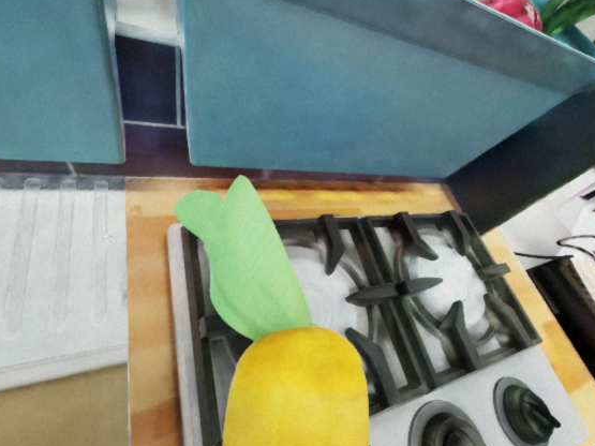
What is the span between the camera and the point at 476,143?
8.72 inches

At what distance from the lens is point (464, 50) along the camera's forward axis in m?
0.14

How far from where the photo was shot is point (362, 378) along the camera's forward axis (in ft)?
0.23

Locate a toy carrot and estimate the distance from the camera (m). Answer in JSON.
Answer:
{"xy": [306, 399], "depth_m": 0.062}

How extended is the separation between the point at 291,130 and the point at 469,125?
130mm

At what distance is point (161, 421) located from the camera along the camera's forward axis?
13.2 centimetres

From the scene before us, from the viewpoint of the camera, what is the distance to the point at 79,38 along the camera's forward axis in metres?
0.10

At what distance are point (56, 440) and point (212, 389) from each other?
0.15 meters

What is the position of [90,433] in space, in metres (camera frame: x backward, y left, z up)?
(-0.184, 0.149, -0.153)

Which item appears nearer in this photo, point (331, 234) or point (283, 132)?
point (283, 132)

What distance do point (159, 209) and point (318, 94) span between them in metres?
0.13

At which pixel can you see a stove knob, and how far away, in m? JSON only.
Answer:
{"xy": [444, 441], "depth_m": 0.150}

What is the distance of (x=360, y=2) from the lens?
10.7 cm

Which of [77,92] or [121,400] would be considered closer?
[77,92]

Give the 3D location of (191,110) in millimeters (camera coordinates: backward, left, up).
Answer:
(-135, 51, 52)

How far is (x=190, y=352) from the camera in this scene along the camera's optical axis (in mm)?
142

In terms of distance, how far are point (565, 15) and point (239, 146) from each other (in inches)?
8.41

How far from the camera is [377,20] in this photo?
0.12 metres

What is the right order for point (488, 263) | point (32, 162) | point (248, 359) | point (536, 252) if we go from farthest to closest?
point (536, 252) → point (488, 263) → point (32, 162) → point (248, 359)
